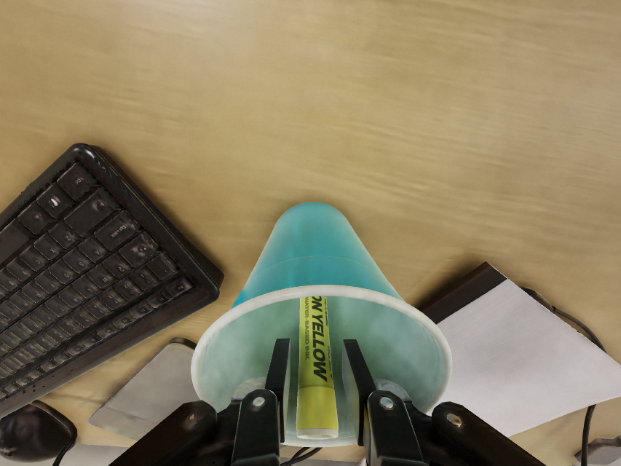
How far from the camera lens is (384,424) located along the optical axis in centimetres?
6.9

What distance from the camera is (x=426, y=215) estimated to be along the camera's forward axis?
0.613 ft

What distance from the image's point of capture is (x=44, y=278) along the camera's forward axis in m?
0.179

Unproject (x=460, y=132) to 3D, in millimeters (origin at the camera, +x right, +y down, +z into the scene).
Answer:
(100, -67, 159)

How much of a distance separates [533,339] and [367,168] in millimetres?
245

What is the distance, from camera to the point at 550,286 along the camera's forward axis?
0.224 meters

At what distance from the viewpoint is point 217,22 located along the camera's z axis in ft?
0.424

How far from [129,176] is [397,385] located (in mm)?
206

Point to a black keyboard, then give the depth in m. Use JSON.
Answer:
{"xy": [2, 352], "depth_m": 0.212}

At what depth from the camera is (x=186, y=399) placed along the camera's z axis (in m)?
0.284

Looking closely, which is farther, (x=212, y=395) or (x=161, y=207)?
(x=161, y=207)

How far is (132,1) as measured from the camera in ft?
0.407

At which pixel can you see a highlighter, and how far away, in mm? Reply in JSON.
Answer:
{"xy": [310, 404], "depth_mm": 105}

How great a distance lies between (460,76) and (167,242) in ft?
0.723

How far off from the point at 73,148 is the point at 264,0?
144mm

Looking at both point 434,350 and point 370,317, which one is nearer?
point 434,350

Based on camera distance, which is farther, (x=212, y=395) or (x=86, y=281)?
(x=86, y=281)

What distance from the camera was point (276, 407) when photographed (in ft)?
0.243

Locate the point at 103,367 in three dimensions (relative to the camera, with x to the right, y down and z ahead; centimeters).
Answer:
(-23.9, 15.6, 26.6)
